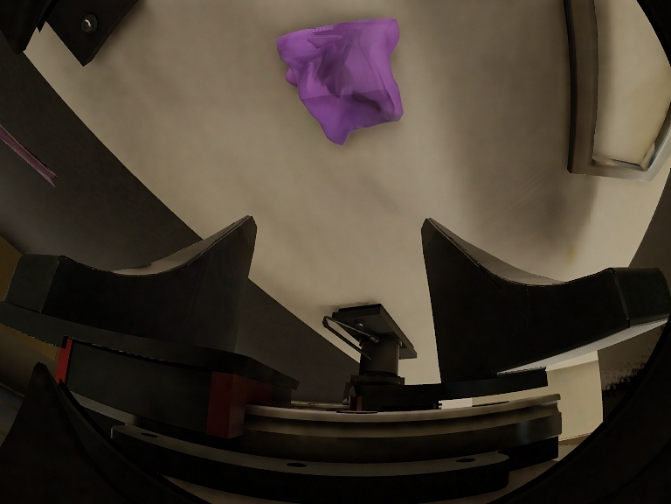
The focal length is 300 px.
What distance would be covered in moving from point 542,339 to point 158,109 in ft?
0.91

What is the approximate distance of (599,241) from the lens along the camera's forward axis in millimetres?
254

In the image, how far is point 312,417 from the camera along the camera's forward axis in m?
0.03

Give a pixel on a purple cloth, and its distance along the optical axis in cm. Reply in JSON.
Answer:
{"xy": [334, 82], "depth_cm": 15.4}

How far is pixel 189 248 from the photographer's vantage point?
3.99 inches

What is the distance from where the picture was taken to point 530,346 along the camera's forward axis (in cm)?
5.7

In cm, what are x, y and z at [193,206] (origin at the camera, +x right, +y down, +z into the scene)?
(-15.1, -4.9, 29.6)

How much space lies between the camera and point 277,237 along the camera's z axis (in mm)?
323

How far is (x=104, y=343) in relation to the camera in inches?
1.24

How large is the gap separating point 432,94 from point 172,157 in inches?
8.87

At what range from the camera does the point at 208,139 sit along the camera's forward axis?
8.91 inches

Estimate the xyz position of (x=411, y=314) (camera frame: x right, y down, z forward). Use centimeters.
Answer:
(11.3, 9.2, 43.4)

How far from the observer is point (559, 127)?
171 millimetres

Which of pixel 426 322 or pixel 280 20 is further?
pixel 426 322

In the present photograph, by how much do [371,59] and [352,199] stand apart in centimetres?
13.6

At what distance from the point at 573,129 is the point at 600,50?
6.5 cm

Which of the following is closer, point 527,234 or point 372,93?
point 372,93

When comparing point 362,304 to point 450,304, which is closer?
point 450,304
